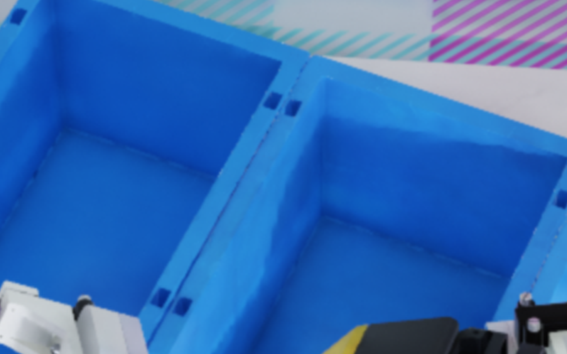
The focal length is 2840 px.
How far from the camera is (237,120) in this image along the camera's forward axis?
4.856ft

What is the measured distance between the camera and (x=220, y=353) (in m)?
1.404

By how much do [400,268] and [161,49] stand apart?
0.171 m

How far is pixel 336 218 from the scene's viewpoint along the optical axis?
1.506 meters

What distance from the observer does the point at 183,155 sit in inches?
59.92

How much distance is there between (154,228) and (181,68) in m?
0.092

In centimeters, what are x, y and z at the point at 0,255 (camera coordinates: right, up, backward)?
(-14.9, -4.1, -149.2)

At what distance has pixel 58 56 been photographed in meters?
1.502

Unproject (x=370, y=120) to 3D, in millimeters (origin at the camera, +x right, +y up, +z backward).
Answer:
(44, 28, -1435)

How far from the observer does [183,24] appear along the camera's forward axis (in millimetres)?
1445

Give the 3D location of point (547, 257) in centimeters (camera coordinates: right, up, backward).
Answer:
(12.6, -3.8, -135.6)

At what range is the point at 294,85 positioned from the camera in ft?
4.663

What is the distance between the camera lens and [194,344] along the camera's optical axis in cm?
135.6

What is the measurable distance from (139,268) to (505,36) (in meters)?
0.267

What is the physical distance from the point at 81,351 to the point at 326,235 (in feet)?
1.275

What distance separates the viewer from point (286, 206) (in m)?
1.436
